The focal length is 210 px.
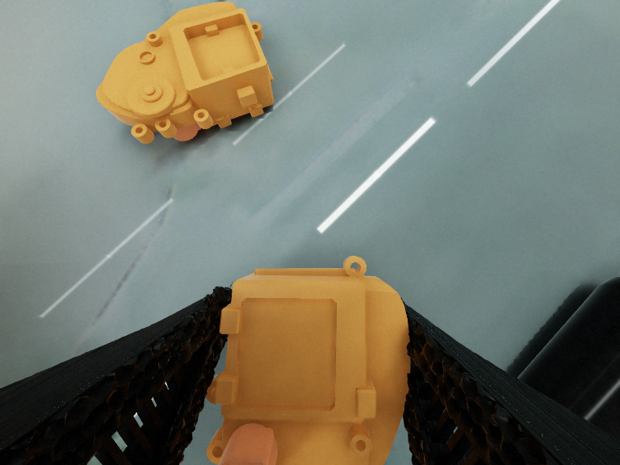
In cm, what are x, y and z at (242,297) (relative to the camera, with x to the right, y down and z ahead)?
(-2.3, 2.2, 7.3)

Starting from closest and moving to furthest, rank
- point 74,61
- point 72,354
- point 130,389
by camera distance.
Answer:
point 130,389 → point 72,354 → point 74,61

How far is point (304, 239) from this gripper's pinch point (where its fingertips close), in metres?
0.05

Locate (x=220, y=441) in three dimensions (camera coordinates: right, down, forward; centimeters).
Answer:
(-3.4, 7.9, 8.1)

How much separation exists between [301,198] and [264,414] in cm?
10.8

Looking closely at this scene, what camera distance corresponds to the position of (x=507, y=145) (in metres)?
0.14

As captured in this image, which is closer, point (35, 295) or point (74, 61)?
point (35, 295)

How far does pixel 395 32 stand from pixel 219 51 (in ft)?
0.41

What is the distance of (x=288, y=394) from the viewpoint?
73mm

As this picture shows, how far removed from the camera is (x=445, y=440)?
0.06m

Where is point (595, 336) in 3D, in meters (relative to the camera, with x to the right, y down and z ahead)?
(0.137, 0.050, 0.102)

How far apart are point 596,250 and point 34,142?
1.234 ft

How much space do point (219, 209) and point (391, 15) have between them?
18.7 cm

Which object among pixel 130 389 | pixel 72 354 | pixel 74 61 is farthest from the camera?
pixel 74 61

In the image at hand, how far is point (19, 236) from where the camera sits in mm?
140

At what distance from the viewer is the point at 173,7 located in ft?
0.52

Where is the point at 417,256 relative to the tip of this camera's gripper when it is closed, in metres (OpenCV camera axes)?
(0.067, -0.018, 0.037)

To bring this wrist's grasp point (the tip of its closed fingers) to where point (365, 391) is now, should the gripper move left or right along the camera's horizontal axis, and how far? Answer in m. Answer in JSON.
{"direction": "right", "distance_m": 0.018}

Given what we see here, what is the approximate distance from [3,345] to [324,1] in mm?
315

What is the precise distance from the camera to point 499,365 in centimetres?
12.4

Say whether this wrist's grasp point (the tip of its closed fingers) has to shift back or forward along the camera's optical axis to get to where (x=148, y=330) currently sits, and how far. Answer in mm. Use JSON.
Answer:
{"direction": "back", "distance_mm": 39}

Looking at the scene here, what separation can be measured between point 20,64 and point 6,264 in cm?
14.6

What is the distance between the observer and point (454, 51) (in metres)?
0.15

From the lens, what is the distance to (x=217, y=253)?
13.6 centimetres

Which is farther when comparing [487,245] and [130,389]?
[487,245]

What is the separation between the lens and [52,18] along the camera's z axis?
0.16 meters
